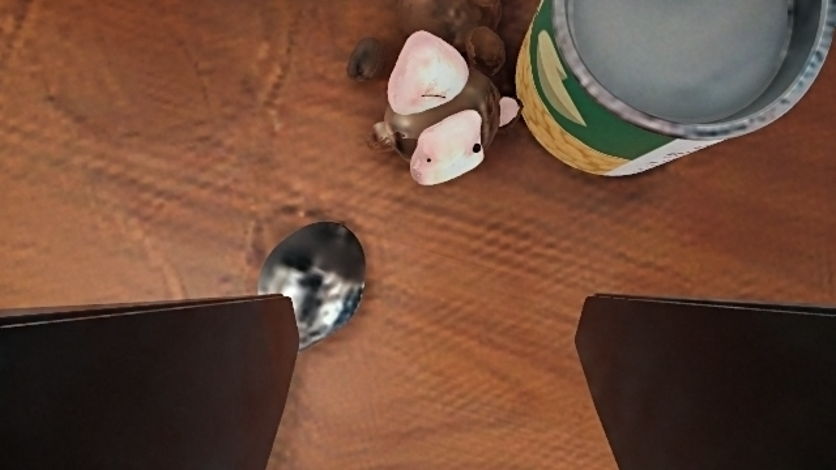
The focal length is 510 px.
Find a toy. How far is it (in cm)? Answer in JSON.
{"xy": [466, 118], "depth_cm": 13.9}
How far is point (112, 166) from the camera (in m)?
0.175
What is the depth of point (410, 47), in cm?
13.7
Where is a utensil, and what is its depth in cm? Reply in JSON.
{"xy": [324, 298], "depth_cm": 15.9}
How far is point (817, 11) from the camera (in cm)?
12.0
